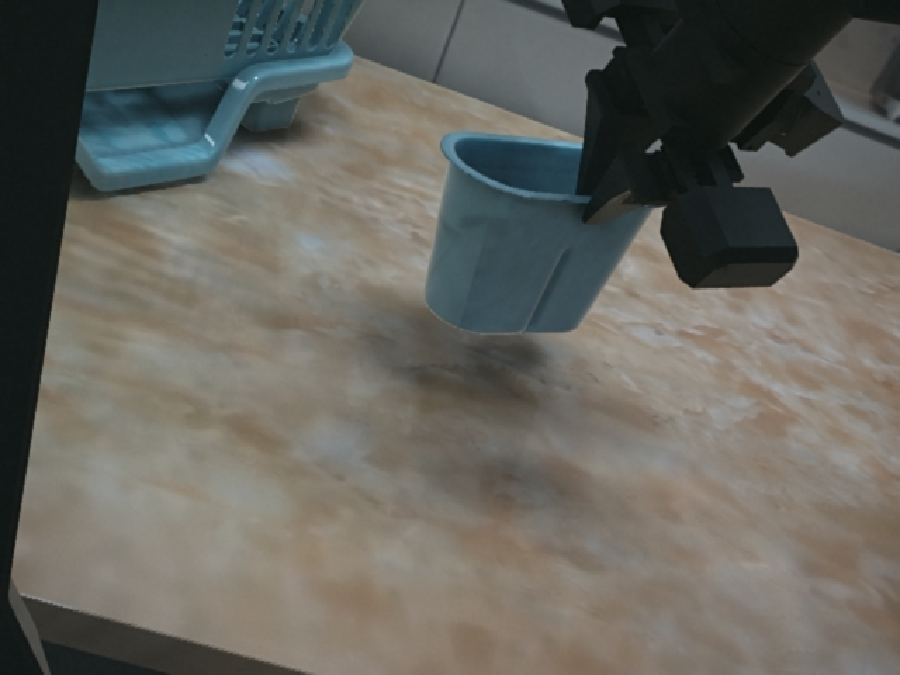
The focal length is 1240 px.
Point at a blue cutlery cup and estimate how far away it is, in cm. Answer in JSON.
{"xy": [494, 228], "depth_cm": 65.5}
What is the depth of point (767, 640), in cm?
61.5
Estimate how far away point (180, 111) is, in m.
0.813
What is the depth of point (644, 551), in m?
0.639
